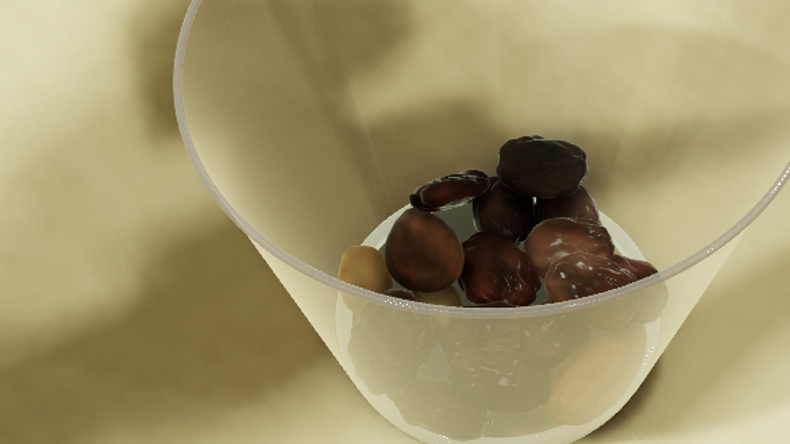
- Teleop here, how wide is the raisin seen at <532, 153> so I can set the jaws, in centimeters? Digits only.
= 1.0
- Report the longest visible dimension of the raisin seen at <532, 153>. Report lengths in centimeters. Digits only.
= 1.5
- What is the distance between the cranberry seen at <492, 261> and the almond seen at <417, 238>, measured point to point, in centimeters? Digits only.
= 1.3
